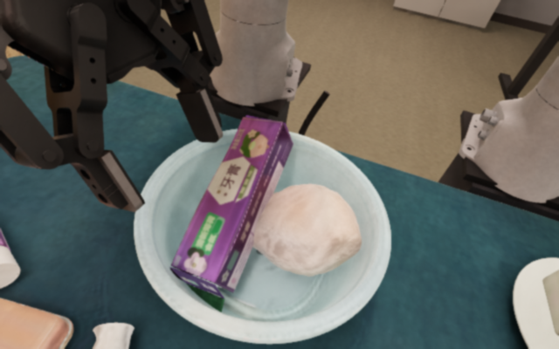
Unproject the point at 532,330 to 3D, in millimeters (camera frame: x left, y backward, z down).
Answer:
(-279, -365, 172)

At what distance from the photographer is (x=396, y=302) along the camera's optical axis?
14.94 inches

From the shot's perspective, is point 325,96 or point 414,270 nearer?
point 414,270

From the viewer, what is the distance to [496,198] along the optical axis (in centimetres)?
53.6

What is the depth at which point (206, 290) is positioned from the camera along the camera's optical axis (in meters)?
0.330

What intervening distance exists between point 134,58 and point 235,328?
20.3cm

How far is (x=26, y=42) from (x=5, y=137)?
0.043 m

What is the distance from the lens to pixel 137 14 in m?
0.164

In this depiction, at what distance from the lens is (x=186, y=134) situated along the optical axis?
533 mm

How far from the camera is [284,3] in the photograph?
0.514 metres

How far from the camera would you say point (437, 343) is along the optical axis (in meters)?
0.353

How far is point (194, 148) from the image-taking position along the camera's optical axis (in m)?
0.391

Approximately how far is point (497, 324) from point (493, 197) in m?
0.231

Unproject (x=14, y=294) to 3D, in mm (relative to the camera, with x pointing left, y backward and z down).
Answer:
(268, -334, 121)

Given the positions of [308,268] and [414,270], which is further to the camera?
[414,270]

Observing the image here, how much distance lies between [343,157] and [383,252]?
0.440 feet

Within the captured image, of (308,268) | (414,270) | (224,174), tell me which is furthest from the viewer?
(414,270)
